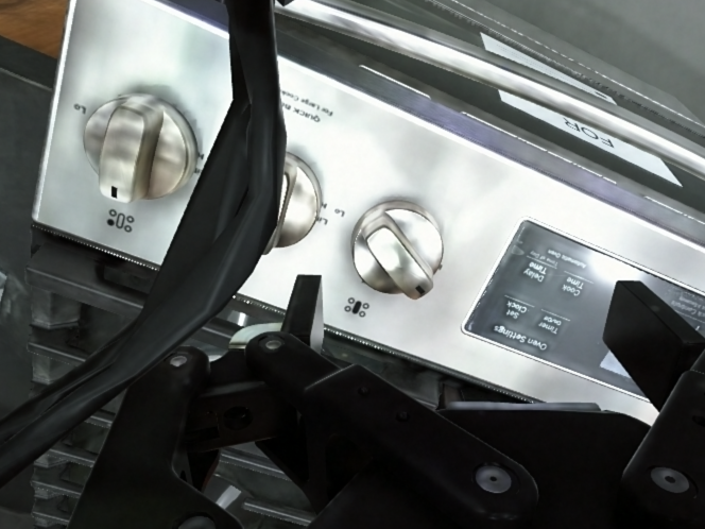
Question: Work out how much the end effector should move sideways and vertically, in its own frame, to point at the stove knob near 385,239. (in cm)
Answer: 2.1 cm left and 1.6 cm down

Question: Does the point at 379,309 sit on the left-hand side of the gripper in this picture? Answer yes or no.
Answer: yes

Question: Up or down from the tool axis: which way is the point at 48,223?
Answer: down

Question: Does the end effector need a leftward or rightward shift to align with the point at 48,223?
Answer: left

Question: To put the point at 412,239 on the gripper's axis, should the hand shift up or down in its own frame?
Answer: down

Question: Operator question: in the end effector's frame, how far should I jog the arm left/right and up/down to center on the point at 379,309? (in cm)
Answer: 2.3 cm left and 7.3 cm down

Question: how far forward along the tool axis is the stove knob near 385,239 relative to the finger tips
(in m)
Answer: 0.090 m

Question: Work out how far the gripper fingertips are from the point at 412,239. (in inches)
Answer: 4.3 in

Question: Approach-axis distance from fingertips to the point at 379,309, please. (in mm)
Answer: 125 mm

